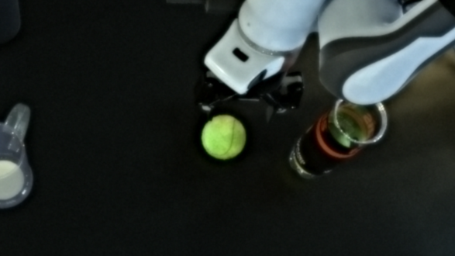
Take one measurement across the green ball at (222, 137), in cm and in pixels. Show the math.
True span ~ 6.8 cm
Edges: (205, 149), (241, 125)
Span in the image = sqrt((241 - 205)**2 + (149 - 125)**2) = 43 px
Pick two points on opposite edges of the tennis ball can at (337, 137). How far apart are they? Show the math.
True span ~ 7.1 cm
Edges: (322, 115), (350, 156)
Span in the image = sqrt((350 - 322)**2 + (156 - 115)**2) = 50 px
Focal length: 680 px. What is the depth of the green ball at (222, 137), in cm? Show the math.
Depth = focal length * true span / span in the image = 680 * 6.8 / 43 = 107.5 cm
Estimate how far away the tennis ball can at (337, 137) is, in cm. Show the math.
Depth = focal length * true span / span in the image = 680 * 7.1 / 50 = 96.6 cm
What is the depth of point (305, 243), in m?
1.079
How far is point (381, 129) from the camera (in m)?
0.919
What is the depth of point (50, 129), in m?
1.045
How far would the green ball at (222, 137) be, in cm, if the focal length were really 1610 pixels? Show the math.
Depth = focal length * true span / span in the image = 1610 * 6.8 / 43 = 254.6 cm
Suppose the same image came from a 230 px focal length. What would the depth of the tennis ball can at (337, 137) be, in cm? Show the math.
Depth = focal length * true span / span in the image = 230 * 7.1 / 50 = 32.7 cm
